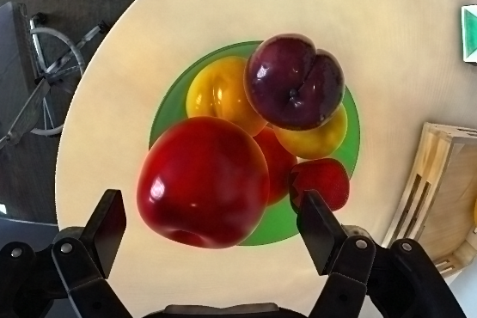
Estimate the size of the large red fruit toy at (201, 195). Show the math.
True span ~ 7.5 cm
Endpoints: (185, 244), (226, 120)
Apparent span = sqrt((226 - 185)**2 + (244 - 120)**2) = 131 px
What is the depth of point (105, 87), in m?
0.238
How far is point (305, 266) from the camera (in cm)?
32.5
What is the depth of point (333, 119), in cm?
14.6
